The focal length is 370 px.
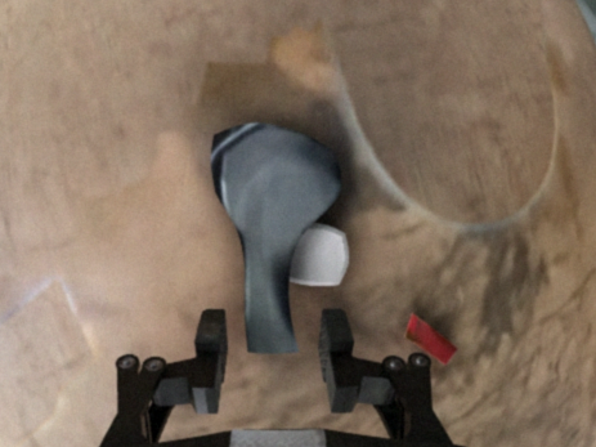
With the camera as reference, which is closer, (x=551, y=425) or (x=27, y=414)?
(x=27, y=414)

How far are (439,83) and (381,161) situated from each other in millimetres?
44

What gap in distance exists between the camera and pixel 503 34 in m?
0.139

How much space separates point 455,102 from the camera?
0.137 meters

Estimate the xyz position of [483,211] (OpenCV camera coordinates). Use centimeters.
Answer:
(7.7, -0.5, 13.9)

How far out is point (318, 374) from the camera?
13.5 centimetres

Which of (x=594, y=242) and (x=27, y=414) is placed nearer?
(x=27, y=414)

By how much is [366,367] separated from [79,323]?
0.365ft

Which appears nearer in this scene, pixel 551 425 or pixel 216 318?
pixel 216 318

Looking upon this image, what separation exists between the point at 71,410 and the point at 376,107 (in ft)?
0.596

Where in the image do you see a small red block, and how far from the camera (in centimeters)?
(438,344), 13.3 centimeters

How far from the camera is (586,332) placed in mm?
148

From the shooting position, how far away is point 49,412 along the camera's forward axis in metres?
0.125

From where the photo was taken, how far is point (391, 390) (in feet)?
0.323

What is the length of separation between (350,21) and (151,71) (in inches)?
3.21

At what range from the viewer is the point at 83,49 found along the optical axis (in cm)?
12.3

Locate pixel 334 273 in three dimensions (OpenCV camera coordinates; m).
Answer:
(0.013, 0.017, 0.127)

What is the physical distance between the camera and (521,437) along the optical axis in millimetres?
146
